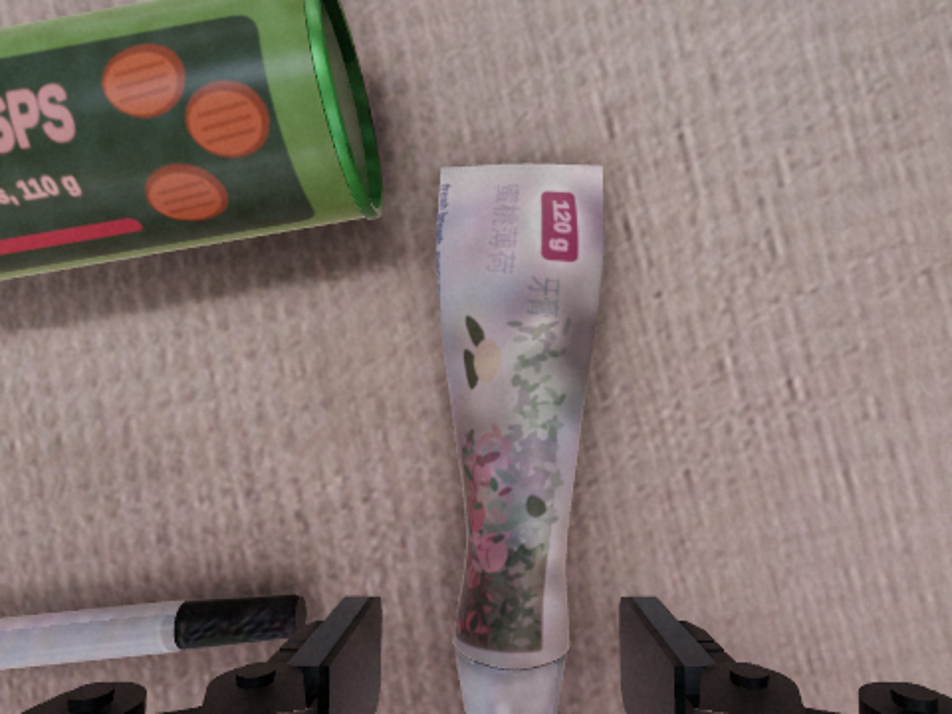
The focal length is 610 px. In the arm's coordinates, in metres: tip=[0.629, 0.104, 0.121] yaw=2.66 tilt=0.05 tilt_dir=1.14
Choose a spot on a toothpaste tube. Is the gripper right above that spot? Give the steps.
Toothpaste tube: pixel (518, 427)
Going straight down, the gripper lands at: (499, 574)
Gap right in the picture ≈ 0.005 m
Gap up in the picture ≈ 0.040 m
Picture right, in the arm's axes = (cos(yaw), sin(yaw)) = (cos(2.66), sin(2.66)) = (-0.886, 0.463)
Picture up, in the arm's axes = (-sin(yaw), cos(yaw)) = (-0.463, -0.886)
Move = gap right × picture right + gap up × picture up = 0.005 × (-0.886, 0.463) + 0.040 × (-0.463, -0.886) = (-0.023, -0.033) m
Goal = tip + move = (0.629, 0.104) + (-0.023, -0.033) = (0.606, 0.071) m
Length of the move = √((-0.023)² + (-0.033)²) = 0.040 m
Lined up (within 0.02 m)? 0.040 ≥ 0.02, so no
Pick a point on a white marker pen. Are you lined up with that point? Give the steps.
White marker pen: pixel (127, 635)
Going straight down, the gripper lands at: (499, 574)
Gap right in the picture ≈ -0.116 m
Gap up in the picture ≈ -0.026 m
Picture right, in the arm's axes = (cos(yaw), sin(yaw)) = (cos(2.66), sin(2.66)) = (-0.886, 0.463)
Picture up, in the arm's axes = (-sin(yaw), cos(yaw)) = (-0.463, -0.886)
Move = gap right × picture right + gap up × picture up = -0.116 × (-0.886, 0.463) + (-0.026) × (-0.463, -0.886) = (0.115, -0.031) m
Goal = tip + move = (0.629, 0.104) + (0.115, -0.031) = (0.744, 0.073) m
Length of the move = √(0.115² + (-0.031)²) = 0.119 m
Lined up (within 0.02 m)? 0.119 ≥ 0.02, so no
